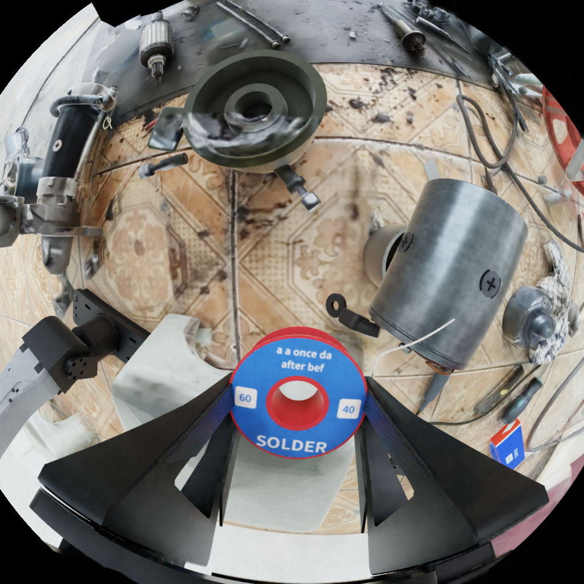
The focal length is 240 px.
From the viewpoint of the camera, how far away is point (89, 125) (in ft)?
0.638

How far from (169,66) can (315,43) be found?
0.217 m

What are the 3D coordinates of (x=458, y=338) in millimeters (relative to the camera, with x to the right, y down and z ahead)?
(91, 25, 109)

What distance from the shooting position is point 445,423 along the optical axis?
1.024ft

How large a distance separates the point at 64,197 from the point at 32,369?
22.3 cm

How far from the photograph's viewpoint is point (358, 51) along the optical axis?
0.198 meters

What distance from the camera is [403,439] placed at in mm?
47

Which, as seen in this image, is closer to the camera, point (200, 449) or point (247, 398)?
point (200, 449)

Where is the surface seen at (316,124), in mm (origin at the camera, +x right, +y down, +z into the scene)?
(20, -136, 164)

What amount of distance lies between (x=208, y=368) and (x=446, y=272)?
0.684 ft

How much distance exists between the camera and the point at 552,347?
0.782 ft

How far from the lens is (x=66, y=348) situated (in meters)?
0.186

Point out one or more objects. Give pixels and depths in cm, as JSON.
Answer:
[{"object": "armature", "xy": [158, 52], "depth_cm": 18.2}, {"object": "dark green housing", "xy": [244, 117], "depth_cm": 19.6}, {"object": "dark grey end cap", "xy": [523, 325], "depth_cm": 22.8}, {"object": "grey motor housing", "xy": [477, 227], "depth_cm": 10.0}]

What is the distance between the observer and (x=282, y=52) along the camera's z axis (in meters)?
0.146

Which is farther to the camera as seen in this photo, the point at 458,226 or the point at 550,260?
the point at 550,260

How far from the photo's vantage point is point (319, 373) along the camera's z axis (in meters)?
0.081

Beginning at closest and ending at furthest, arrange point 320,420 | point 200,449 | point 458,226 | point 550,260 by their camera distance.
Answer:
1. point 200,449
2. point 320,420
3. point 458,226
4. point 550,260

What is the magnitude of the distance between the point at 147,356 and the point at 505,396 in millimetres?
561
